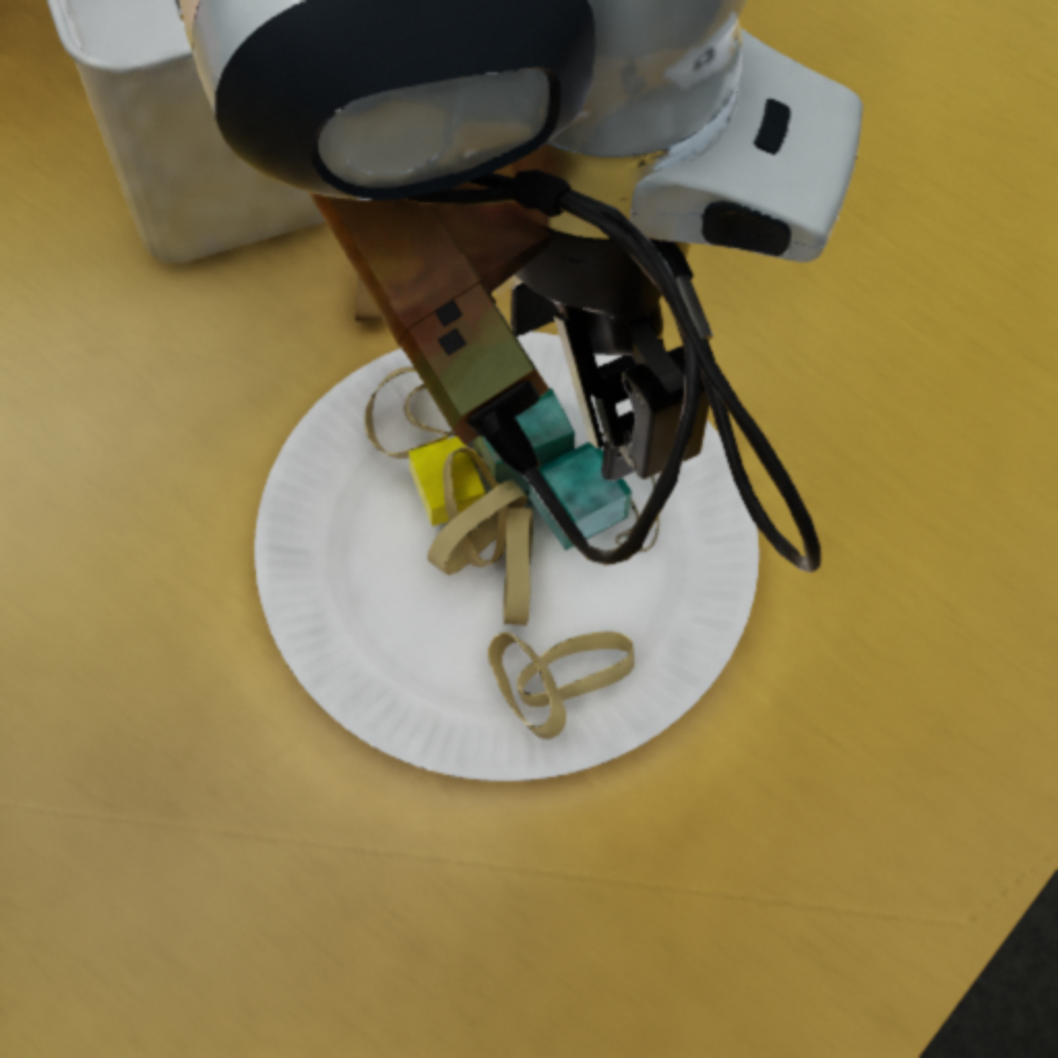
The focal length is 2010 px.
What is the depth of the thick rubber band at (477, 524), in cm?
91.1
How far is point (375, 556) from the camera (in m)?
0.910
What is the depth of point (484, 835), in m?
0.853
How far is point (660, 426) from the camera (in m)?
0.752
